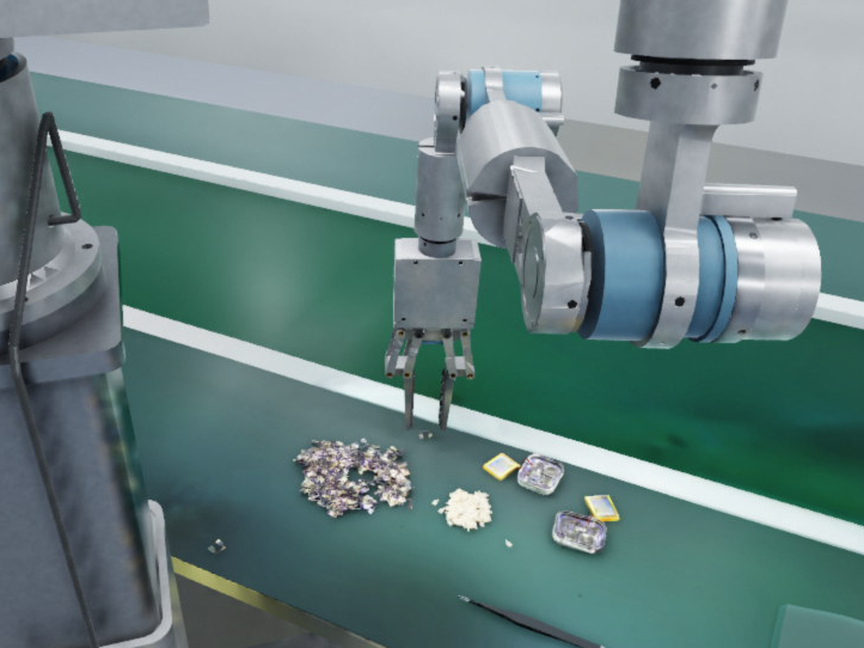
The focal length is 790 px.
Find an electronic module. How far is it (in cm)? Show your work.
Location: (587, 536)
Opposite edges: (558, 513), (605, 525)
Size in pixels = √((605 − 558)² + (525 − 513)²) = 49 px
Actual size ≈ 4.7 cm
Distance from the camera = focal length × actual size ÷ size in pixels = 790 × 4.7 ÷ 49 = 75.8 cm
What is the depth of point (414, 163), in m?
1.587
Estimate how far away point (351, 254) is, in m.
1.311
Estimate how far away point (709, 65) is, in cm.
35.8
